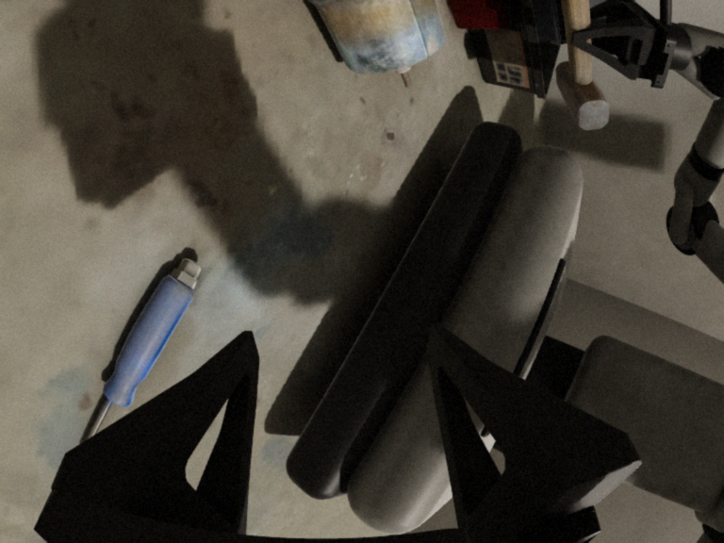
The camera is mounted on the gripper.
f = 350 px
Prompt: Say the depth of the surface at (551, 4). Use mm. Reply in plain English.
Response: That's 387 mm.

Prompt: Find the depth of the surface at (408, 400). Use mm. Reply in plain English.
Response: Estimated at 303 mm.

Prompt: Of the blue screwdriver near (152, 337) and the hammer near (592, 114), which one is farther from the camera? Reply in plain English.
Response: It's the hammer.

